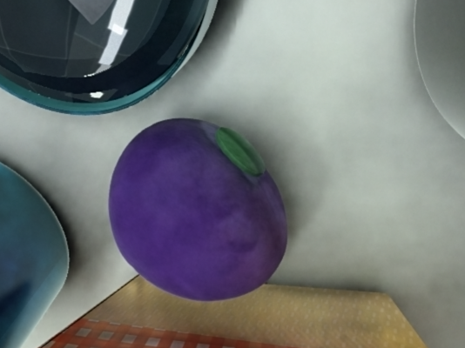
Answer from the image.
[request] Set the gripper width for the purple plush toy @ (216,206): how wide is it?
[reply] 6.9 centimetres
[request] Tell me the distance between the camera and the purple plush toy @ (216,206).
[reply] 13.7 centimetres
